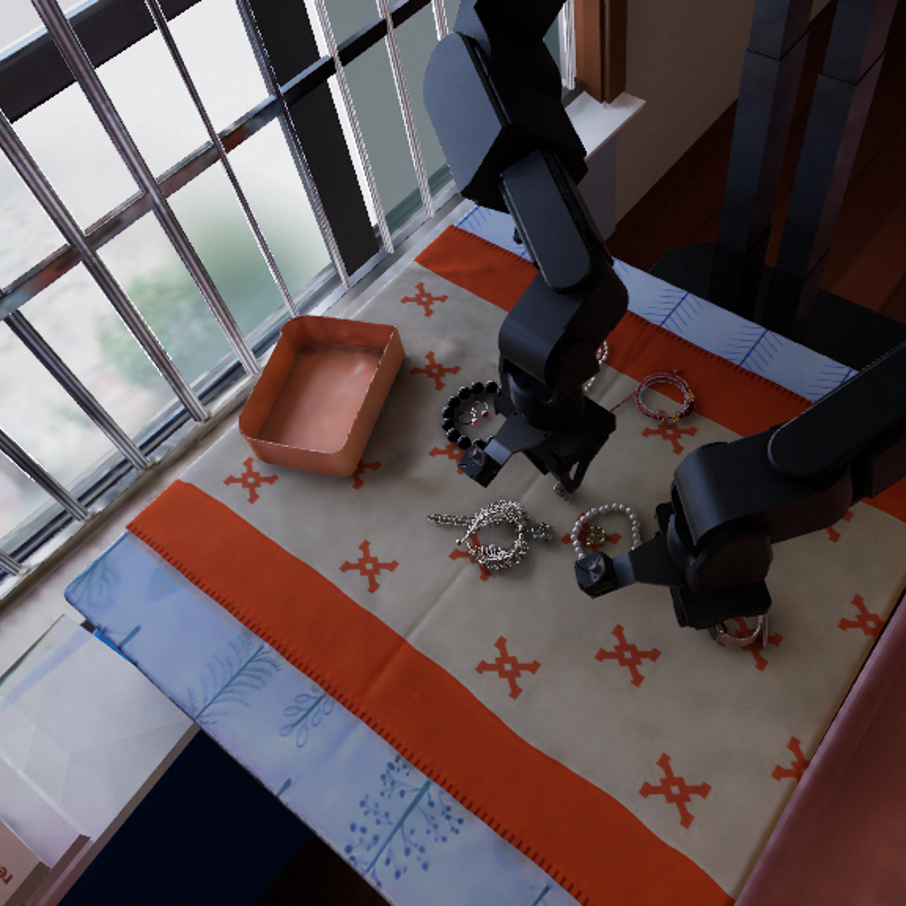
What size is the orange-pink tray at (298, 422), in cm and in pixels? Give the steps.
Actual size ≈ 18.8 cm
Edges: (287, 467), (350, 319)
Apparent size = √((350 - 287)² + (467 - 319)²) = 161 px
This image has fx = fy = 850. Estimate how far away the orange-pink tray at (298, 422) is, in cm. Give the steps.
Depth = focal length · actual size / apparent size = 850 · 18.8 / 161 = 99.3 cm
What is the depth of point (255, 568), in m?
0.861
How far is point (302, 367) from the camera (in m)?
1.000
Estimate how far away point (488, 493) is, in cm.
88.6
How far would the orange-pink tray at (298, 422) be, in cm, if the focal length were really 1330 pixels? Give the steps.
Depth = focal length · actual size / apparent size = 1330 · 18.8 / 161 = 155.3 cm
